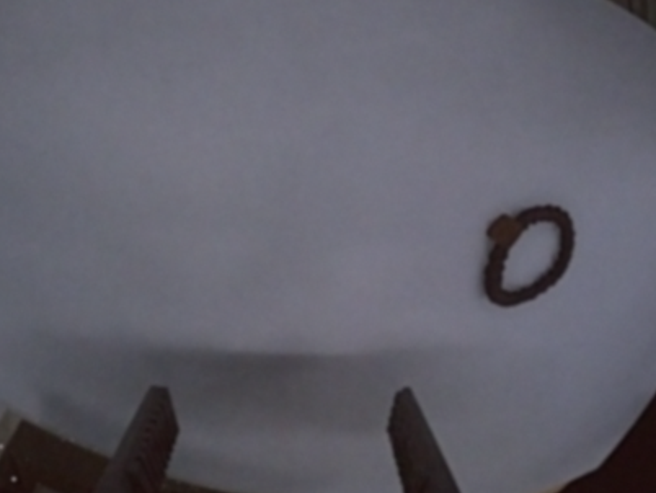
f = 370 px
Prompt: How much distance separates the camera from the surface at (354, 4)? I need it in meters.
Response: 0.120

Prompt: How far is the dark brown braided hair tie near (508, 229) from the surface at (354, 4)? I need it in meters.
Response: 0.122

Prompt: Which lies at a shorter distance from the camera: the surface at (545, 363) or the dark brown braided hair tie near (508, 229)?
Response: dark brown braided hair tie near (508, 229)

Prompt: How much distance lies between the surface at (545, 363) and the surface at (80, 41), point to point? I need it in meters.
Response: 0.328

